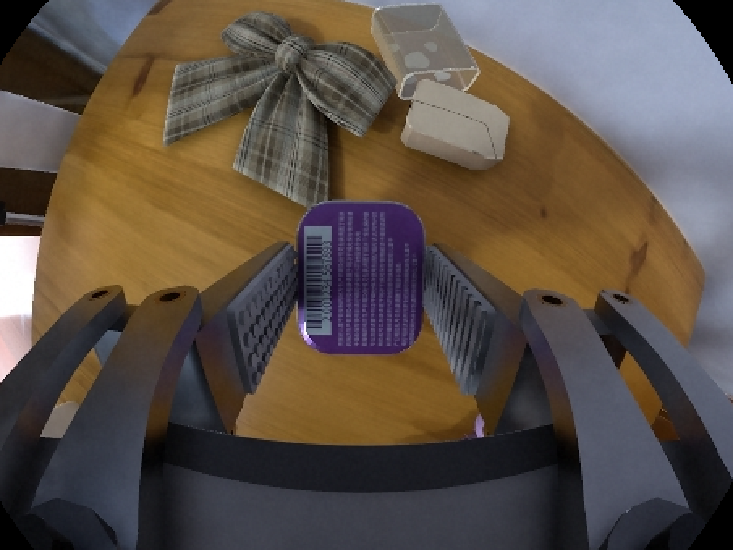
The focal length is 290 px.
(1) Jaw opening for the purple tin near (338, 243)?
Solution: 4.5 cm
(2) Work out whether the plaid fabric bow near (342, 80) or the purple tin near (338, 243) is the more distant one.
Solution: the plaid fabric bow
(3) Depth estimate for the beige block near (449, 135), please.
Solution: 13.1 cm
